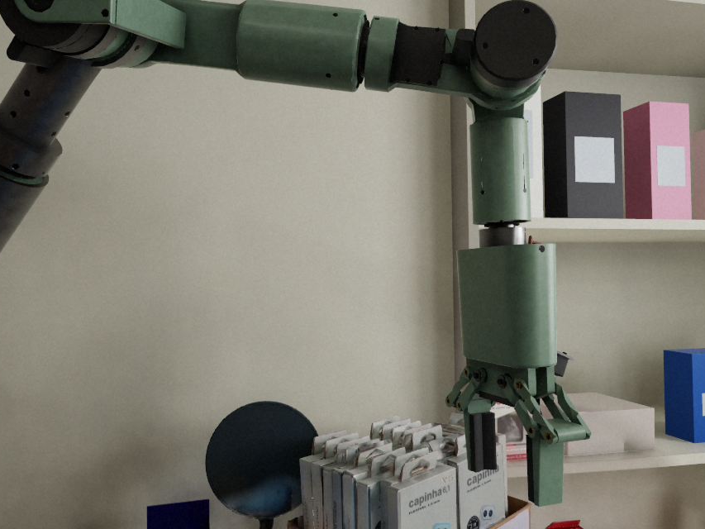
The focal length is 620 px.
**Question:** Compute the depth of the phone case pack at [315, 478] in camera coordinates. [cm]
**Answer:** The distance from the camera to the phone case pack at [315, 478] comes out to 64.3 cm.

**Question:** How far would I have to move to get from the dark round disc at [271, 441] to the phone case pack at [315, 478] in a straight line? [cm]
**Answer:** The straight-line distance between the dark round disc at [271, 441] and the phone case pack at [315, 478] is 8.5 cm.

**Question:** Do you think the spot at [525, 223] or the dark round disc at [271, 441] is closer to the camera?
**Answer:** Comparing the spot at [525, 223] with the dark round disc at [271, 441], the nearer to the camera is the dark round disc at [271, 441].

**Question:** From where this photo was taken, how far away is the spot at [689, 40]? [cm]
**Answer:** The depth of the spot at [689, 40] is 109.1 cm.

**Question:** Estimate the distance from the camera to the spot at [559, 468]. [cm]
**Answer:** Measured from the camera, the spot at [559, 468] is 46.5 cm away.

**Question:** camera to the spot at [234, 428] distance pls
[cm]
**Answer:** The depth of the spot at [234, 428] is 69.8 cm.

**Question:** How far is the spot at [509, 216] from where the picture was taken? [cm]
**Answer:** The distance between the lens and the spot at [509, 216] is 49.2 cm.

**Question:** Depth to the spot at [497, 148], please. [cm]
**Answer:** Judging by eye, the spot at [497, 148] is 49.4 cm from the camera.

